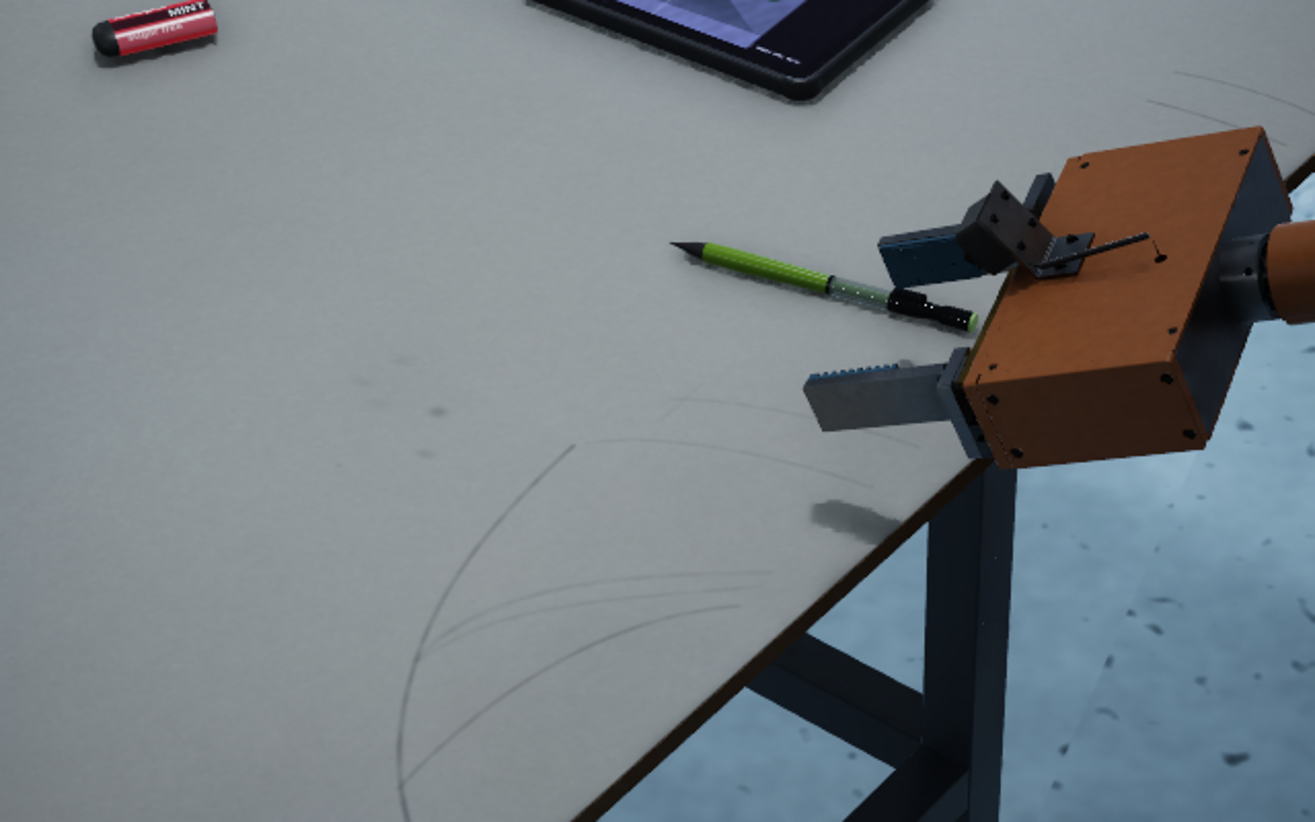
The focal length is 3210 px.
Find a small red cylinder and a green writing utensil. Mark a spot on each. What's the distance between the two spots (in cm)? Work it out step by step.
Small red cylinder: pixel (153, 31), depth ~ 161.0 cm
Green writing utensil: pixel (728, 259), depth ~ 145.7 cm
Offset across the image ~ 31.0 cm
Depth offset = 161.0 - 145.7 = 15.3 cm
Distance = sqrt(offset across the image**2 + depth offset**2) = sqrt(31.0**2 + 15.3**2) = 34.6 cm
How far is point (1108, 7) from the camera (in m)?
1.62
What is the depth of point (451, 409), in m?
1.39
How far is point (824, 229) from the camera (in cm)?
148.4
